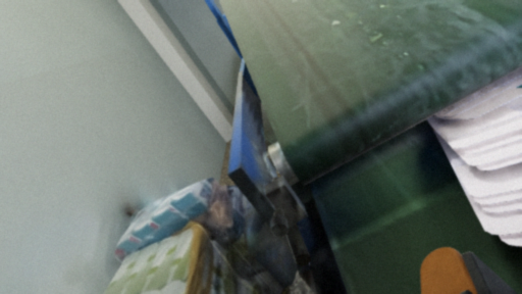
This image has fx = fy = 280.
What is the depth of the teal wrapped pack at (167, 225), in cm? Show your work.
Real span ≈ 45.8 cm
Opposite edges: (115, 249), (231, 197)
Apparent span = sqrt((231 - 115)^2 + (249 - 197)^2) = 127 px
Distance from the camera = focal length * real span / apparent span = 280 * 45.8 / 127 = 101.0 cm
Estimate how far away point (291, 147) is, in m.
0.25
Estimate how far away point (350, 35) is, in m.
0.29
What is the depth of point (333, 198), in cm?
29.8
